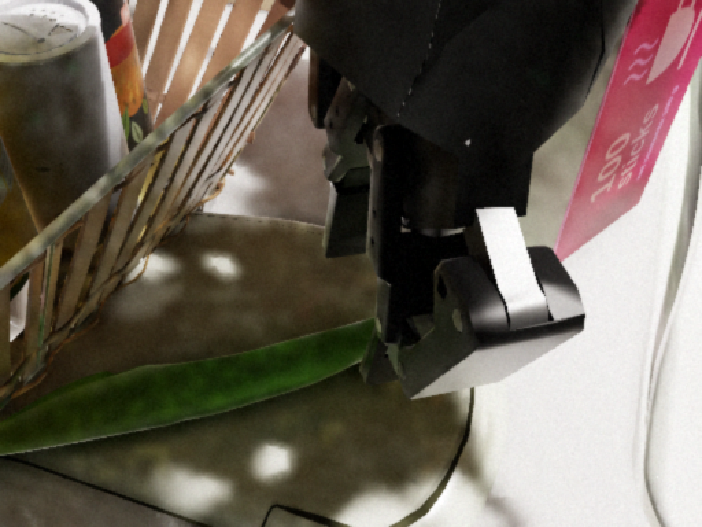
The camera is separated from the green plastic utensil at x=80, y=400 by 10.6 inches.
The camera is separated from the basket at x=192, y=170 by 11.3 inches.
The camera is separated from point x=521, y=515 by 10.4 inches.
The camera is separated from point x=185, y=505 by 10.2 inches.
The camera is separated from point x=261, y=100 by 12.2 inches.
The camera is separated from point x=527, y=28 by 5.7 inches.
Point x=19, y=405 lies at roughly 10.9 inches from the camera.
